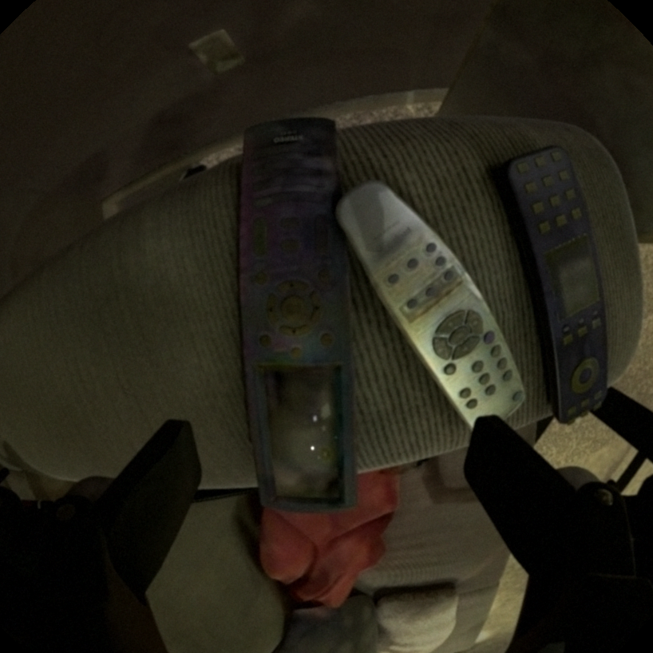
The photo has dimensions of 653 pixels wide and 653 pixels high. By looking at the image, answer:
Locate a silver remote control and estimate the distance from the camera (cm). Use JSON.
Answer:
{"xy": [480, 372], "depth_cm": 15.2}

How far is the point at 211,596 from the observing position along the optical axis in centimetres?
31.1

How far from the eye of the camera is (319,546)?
43.5 cm

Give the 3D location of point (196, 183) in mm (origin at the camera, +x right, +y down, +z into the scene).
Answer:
(-90, -101, 181)

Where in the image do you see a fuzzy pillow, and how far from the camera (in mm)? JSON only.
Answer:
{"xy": [405, 623], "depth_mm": 559}

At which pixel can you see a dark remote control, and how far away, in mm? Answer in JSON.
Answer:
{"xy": [583, 370], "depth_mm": 160}

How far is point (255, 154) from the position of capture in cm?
13.4

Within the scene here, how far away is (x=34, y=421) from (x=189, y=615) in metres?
0.353

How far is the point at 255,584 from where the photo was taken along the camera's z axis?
1.244ft

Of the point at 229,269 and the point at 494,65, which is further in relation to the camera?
the point at 494,65

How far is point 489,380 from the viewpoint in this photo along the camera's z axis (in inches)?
6.06

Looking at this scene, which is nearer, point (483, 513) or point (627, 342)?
point (627, 342)

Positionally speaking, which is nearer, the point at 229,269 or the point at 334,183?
the point at 334,183

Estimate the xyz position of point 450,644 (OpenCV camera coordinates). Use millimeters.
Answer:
(574, 1437, 723)

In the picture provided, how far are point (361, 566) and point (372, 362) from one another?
2.155 feet

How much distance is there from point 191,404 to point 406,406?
14.4 cm

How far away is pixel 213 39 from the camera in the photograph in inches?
13.11

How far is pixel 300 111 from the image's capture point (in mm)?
697

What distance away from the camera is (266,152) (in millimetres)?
134

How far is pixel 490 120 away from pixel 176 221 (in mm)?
235
